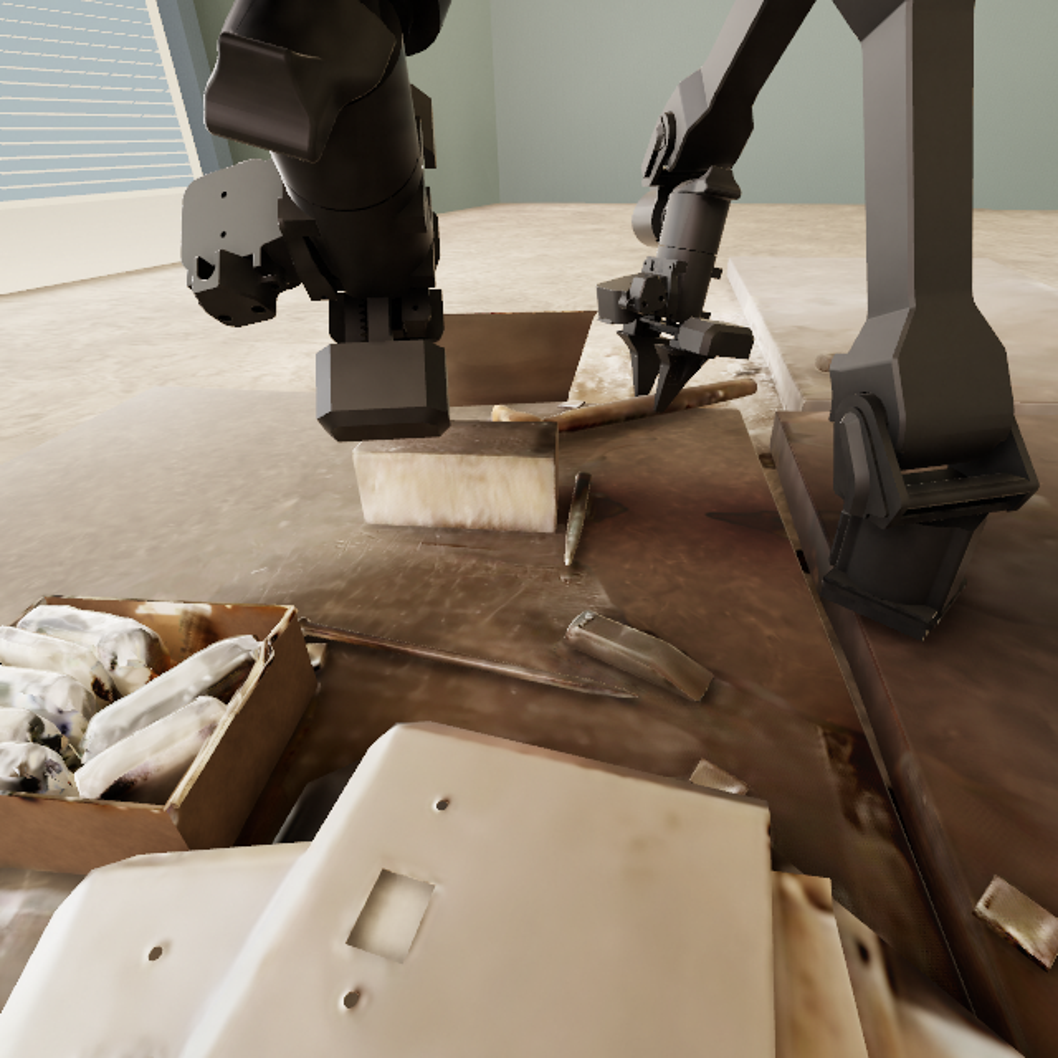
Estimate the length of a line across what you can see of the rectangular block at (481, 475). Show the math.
Real span ≈ 15.6 cm
Endpoints: (355, 472), (558, 477)
Apparent span = √((558 - 355)² + (477 - 472)²) = 203 px
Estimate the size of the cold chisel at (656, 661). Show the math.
Real span ≈ 8.3 cm
Endpoints: (570, 624), (708, 684)
Apparent span = √((708 - 570)² + (684 - 624)²) = 150 px
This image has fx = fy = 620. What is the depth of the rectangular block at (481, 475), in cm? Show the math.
Depth = focal length × real span / apparent span = 620 × 15.6 / 203 = 47.6 cm
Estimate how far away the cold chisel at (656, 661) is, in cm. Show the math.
Depth = focal length × real span / apparent span = 620 × 8.3 / 150 = 34.3 cm
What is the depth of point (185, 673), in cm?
28.5
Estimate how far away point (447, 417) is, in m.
0.30
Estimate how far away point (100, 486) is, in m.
0.57
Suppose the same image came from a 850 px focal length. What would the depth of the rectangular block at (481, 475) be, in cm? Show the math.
Depth = focal length × real span / apparent span = 850 × 15.6 / 203 = 65.3 cm
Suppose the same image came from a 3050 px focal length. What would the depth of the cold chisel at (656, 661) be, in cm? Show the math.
Depth = focal length × real span / apparent span = 3050 × 8.3 / 150 = 168.8 cm
